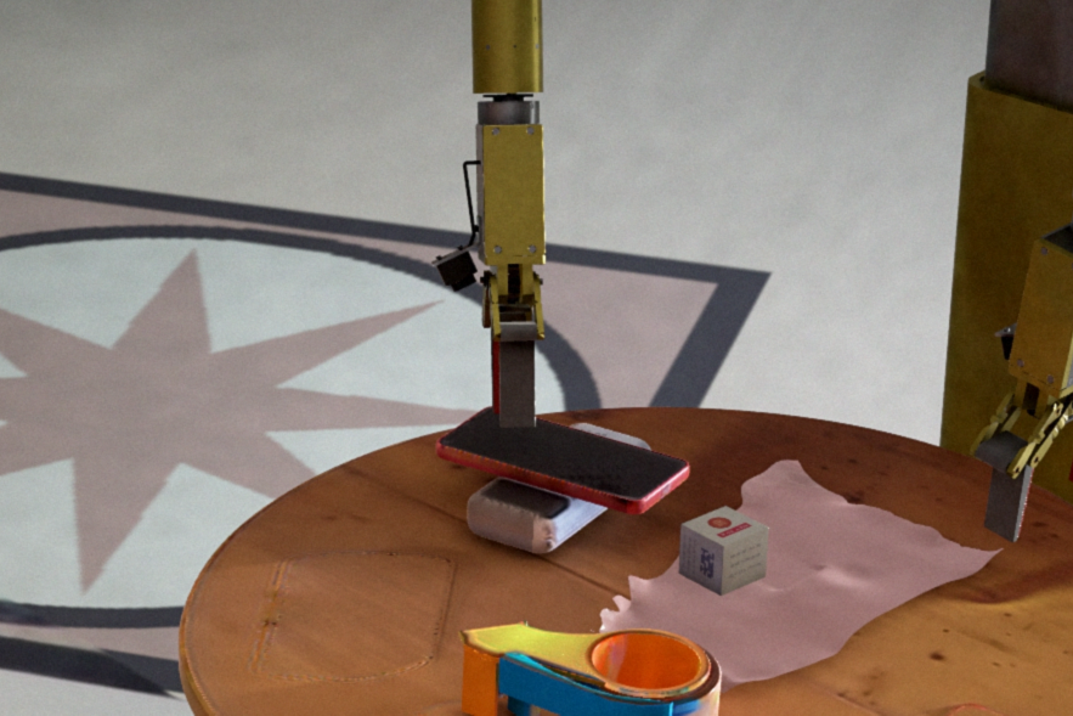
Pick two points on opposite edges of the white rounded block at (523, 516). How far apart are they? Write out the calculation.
Actual size: about 7.7 cm
Opposite edges: (469, 500), (577, 532)
Apparent size = sqrt((577 - 469)^2 + (532 - 500)^2) = 113 px
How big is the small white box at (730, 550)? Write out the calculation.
Actual size: about 5.8 cm
Opposite edges: (679, 548), (766, 553)
Apparent size = sqrt((766 - 679)^2 + (553 - 548)^2) = 87 px
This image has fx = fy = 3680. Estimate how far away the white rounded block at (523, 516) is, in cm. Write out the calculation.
Depth = focal length * actual size / apparent size = 3680 * 7.7 / 113 = 250.8 cm
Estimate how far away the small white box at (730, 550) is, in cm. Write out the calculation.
Depth = focal length * actual size / apparent size = 3680 * 5.8 / 87 = 245.3 cm
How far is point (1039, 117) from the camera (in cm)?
261.1
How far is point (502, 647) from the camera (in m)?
2.28
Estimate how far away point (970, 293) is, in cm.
269.8
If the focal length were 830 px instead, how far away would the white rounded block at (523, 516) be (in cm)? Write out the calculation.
Depth = focal length * actual size / apparent size = 830 * 7.7 / 113 = 56.6 cm
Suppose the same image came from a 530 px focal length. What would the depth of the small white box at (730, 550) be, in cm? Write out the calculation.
Depth = focal length * actual size / apparent size = 530 * 5.8 / 87 = 35.3 cm
